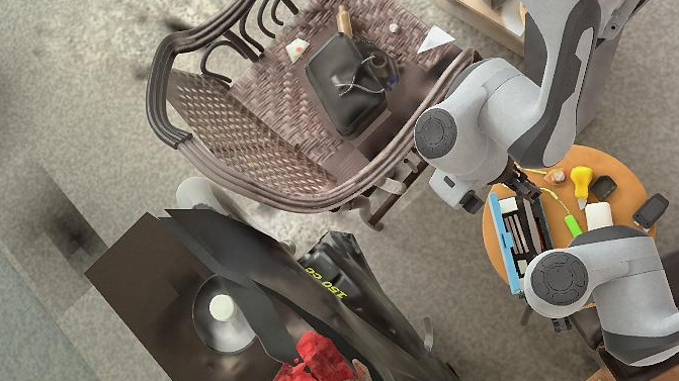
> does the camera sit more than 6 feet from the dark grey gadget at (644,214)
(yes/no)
No
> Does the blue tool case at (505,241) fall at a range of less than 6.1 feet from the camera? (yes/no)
Yes
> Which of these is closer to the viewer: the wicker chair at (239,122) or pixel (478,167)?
Pixel (478,167)
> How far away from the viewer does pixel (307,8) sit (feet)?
7.1 feet
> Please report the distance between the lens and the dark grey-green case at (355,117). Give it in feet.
6.5 feet
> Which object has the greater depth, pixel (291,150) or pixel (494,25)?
Pixel (494,25)
